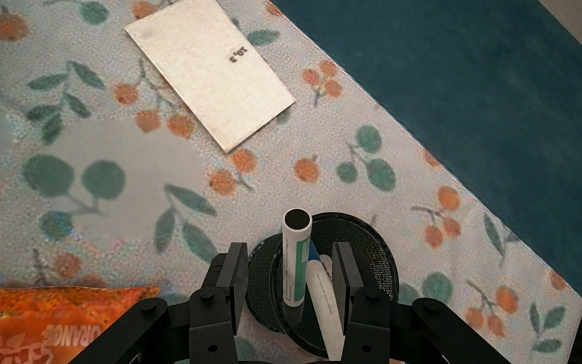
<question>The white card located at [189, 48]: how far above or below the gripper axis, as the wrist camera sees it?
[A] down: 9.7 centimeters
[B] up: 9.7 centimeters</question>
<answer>[B]</answer>
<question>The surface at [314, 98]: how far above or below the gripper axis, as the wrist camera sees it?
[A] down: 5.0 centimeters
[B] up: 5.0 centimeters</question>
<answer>[B]</answer>
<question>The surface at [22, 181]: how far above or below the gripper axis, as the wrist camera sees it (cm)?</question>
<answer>up: 0.2 centimeters</answer>
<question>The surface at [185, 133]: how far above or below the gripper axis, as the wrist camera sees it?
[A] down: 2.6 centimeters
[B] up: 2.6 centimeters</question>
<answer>[B]</answer>
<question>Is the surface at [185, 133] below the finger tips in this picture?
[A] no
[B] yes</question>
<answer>[A]</answer>
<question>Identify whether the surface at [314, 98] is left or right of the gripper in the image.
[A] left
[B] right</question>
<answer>[B]</answer>
